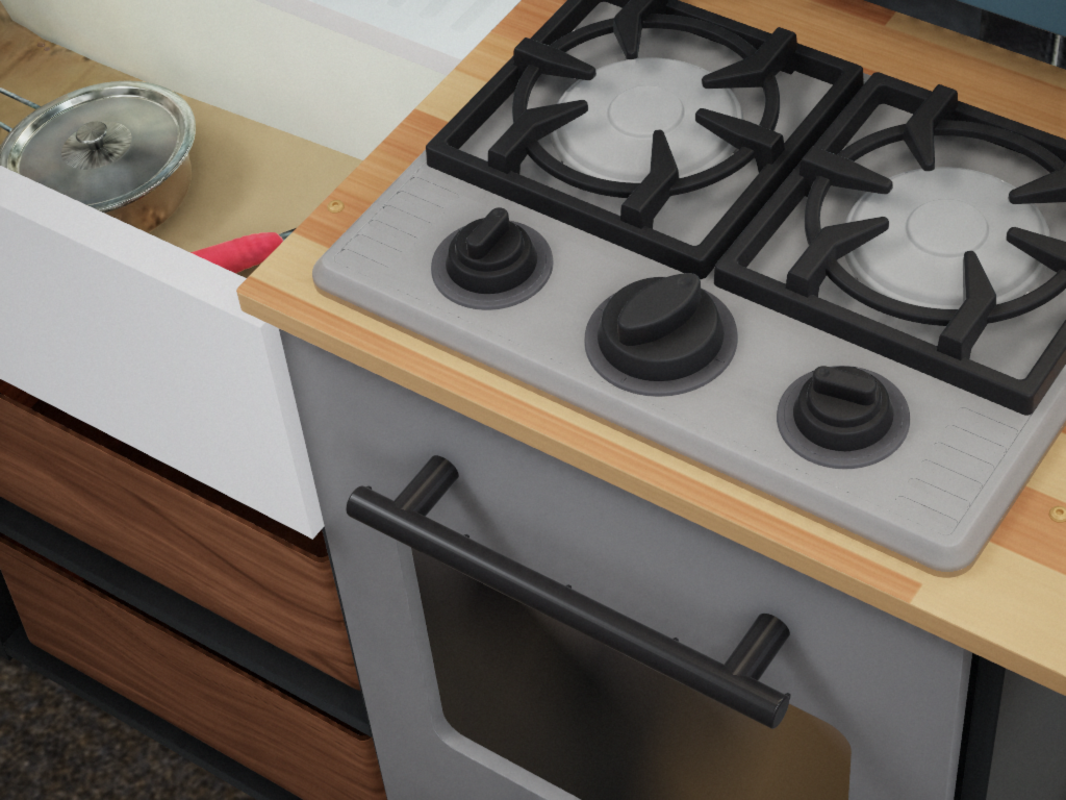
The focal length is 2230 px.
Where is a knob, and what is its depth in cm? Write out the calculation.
Location: (675, 323)
Edge pixels: (597, 337), (722, 320)
Size in the image = √((722 − 597)² + (337 − 320)²) = 126 px
Physical size ≈ 4.8 cm
Distance = focal length × physical size / size in the image = 2230 × 4.8 / 126 = 85.0 cm
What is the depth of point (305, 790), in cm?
131.2
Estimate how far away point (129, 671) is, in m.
1.347
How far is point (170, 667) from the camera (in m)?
1.302
